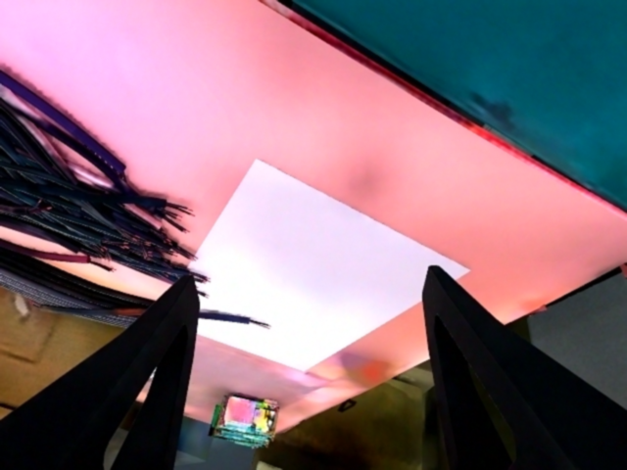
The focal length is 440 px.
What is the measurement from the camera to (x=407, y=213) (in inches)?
12.87

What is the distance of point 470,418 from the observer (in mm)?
115

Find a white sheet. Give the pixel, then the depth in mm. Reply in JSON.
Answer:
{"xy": [313, 295], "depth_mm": 428}

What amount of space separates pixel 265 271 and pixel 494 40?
0.265 m

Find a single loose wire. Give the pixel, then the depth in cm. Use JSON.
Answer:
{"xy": [74, 311], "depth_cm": 46.5}

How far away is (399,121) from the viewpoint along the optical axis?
26.8 centimetres

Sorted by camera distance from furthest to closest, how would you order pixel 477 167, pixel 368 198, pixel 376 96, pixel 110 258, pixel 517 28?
pixel 110 258 → pixel 368 198 → pixel 477 167 → pixel 376 96 → pixel 517 28

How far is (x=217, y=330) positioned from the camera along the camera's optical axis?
514mm

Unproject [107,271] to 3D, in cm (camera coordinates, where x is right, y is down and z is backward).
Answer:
(-21.1, 3.8, -45.1)

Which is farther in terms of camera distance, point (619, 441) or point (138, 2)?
point (138, 2)

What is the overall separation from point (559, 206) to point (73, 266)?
44.5cm

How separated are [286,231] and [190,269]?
11.6 centimetres

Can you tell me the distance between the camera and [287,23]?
0.233m

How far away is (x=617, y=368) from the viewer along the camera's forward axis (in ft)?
1.733

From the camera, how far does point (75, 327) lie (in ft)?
1.600

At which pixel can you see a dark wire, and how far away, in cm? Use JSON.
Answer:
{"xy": [79, 135], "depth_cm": 30.3}

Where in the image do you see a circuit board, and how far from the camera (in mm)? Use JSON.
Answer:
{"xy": [262, 417], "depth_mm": 661}

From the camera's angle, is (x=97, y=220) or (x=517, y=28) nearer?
(x=517, y=28)

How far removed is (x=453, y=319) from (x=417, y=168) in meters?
0.198

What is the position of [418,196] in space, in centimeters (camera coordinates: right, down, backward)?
(7.5, -2.7, -31.2)

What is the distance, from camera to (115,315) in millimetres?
479
